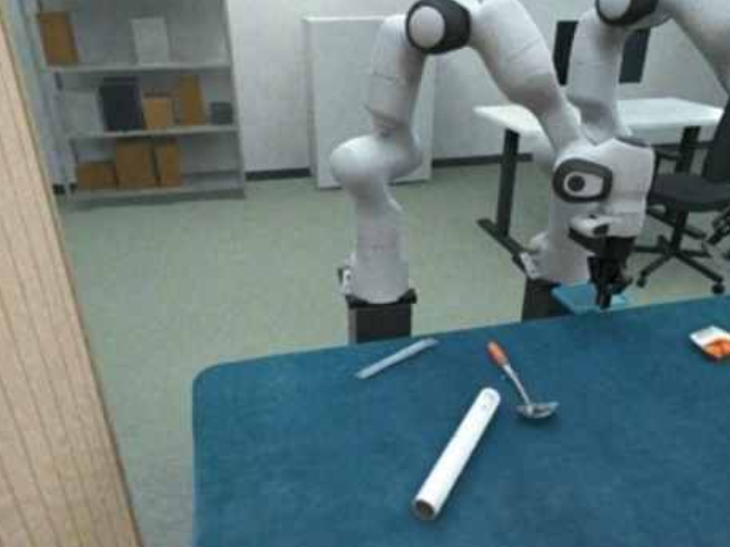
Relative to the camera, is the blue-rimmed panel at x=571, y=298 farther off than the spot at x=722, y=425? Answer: yes
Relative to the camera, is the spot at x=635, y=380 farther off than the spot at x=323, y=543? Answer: yes
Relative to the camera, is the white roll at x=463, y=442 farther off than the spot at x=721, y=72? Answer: no
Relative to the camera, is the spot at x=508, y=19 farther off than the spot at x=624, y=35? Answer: no
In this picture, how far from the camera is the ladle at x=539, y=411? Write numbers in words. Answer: one thousand twenty-three millimetres
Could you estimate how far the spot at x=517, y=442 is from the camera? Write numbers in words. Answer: one thousand four millimetres
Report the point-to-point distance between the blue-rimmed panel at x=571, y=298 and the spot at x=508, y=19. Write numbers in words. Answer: five hundred eighty-six millimetres
